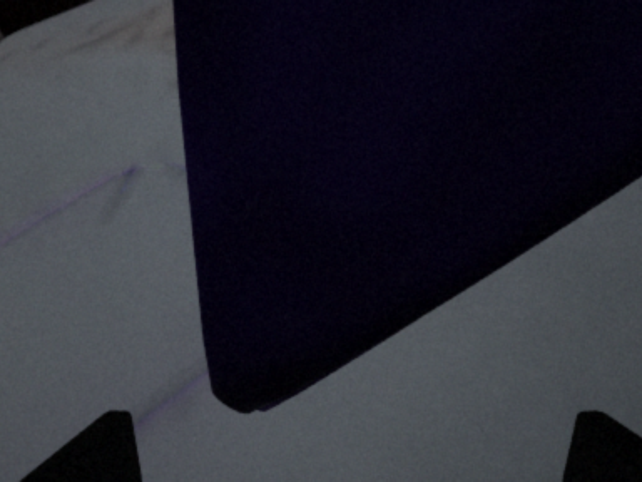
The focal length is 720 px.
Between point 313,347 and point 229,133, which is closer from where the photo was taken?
point 229,133

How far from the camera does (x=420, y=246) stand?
0.074 metres

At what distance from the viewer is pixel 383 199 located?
70 millimetres

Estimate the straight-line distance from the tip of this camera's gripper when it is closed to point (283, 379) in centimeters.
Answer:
1.6

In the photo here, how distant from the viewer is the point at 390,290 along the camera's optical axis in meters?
0.078

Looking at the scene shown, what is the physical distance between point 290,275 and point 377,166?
15 millimetres

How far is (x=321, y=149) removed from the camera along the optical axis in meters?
0.065

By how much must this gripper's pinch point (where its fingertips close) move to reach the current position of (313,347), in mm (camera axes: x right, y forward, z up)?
(-5, -12, 15)

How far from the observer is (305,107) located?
0.202ft

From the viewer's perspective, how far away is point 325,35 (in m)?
0.058

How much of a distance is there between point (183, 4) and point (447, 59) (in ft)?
0.073

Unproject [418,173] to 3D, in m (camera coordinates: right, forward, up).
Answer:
(0.009, 0.068, 0.006)

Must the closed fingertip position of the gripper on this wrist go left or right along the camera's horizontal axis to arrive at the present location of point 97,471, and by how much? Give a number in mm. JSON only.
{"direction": "left", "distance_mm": 28}

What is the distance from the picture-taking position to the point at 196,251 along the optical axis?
72 millimetres

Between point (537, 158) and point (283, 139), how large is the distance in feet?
0.082

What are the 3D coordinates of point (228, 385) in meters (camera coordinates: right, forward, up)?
(-0.011, 0.086, -0.017)

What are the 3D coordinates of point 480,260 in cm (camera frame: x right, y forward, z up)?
(1.7, 7.7, -0.2)

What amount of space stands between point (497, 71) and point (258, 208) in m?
0.025

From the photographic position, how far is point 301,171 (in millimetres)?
66

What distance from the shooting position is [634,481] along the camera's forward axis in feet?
0.246

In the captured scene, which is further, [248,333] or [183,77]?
[248,333]

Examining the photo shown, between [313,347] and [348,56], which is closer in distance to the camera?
[348,56]

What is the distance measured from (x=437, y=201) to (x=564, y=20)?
0.066 feet
